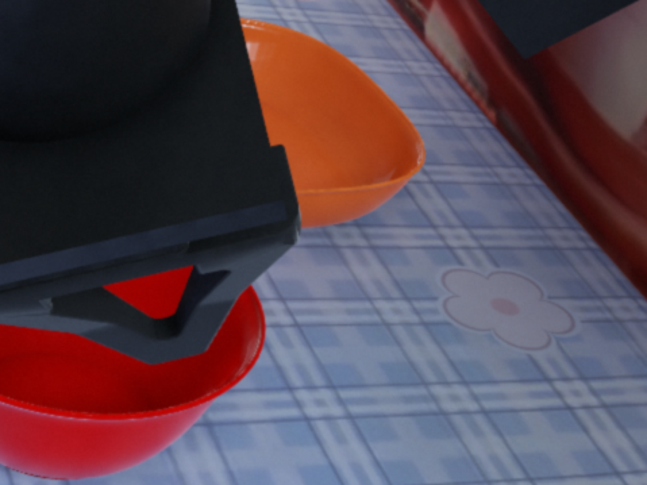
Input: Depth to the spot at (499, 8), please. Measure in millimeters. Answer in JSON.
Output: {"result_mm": 278}
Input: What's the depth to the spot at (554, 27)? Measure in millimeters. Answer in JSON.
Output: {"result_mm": 285}
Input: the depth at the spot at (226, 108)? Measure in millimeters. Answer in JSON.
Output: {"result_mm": 270}
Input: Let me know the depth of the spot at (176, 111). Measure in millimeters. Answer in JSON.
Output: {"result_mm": 270}
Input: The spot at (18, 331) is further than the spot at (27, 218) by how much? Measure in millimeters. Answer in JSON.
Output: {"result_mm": 231}
